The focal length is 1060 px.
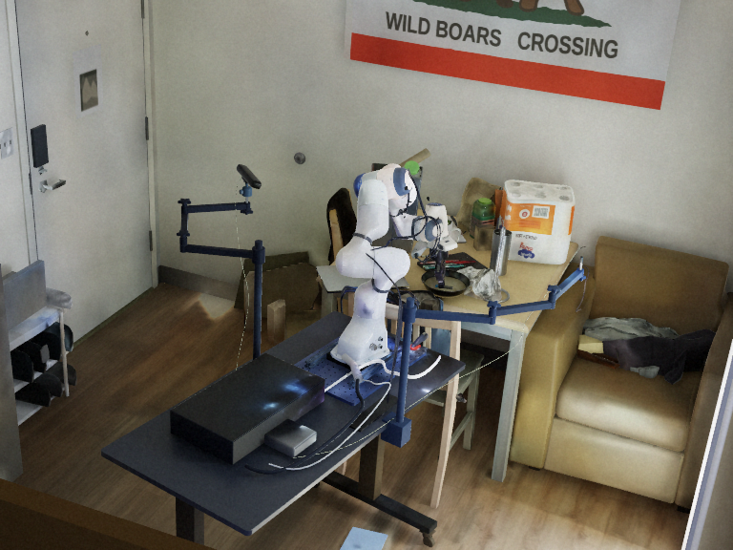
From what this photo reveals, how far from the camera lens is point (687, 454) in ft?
13.848

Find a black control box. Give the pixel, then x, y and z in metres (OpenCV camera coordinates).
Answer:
(225, 422), at (-0.433, 0.453, 3.269)

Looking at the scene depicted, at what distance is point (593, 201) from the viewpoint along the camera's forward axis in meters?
4.789

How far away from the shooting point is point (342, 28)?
194.19 inches

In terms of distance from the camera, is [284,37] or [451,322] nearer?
[451,322]

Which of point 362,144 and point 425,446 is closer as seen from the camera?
point 425,446

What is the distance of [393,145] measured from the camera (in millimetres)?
5067

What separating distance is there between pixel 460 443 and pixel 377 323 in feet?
3.991

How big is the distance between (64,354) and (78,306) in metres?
0.505

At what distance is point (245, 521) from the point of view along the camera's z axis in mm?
2998

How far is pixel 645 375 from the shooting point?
443.1 centimetres

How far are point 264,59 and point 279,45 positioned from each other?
0.111m

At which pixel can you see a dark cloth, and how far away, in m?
[678,359], 4.455 m

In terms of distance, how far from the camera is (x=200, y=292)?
5.878 meters

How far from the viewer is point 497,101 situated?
477.9cm

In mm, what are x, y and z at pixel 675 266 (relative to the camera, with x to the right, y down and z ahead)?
(1336, -35, 4605)

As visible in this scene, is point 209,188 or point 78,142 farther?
point 209,188

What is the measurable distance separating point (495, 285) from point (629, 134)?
36.79 inches

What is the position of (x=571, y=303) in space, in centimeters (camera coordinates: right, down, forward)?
(87.5, 12.0, 454.9)
